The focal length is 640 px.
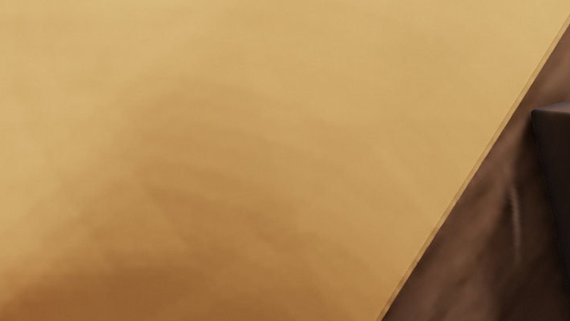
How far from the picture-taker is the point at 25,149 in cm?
12.8

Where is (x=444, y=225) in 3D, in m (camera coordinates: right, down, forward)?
(0.032, 0.013, 0.129)

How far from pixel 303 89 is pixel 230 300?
45 mm

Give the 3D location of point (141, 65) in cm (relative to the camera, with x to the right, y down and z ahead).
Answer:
(-2.8, -1.8, 12.5)

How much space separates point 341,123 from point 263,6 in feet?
0.088

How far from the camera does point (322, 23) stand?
0.124 meters

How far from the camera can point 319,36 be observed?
124 mm

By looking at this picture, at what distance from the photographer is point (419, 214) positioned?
12.7 centimetres

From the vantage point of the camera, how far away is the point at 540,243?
129mm

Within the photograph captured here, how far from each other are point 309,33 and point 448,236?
0.049m

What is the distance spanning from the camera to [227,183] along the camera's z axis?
12.8cm

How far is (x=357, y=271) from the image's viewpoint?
0.129 meters

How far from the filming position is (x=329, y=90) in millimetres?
125

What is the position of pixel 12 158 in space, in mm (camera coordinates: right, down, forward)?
(-54, 0, 128)

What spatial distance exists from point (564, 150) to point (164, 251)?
0.078 m

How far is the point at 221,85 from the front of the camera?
4.94 inches

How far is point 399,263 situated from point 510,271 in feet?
0.074
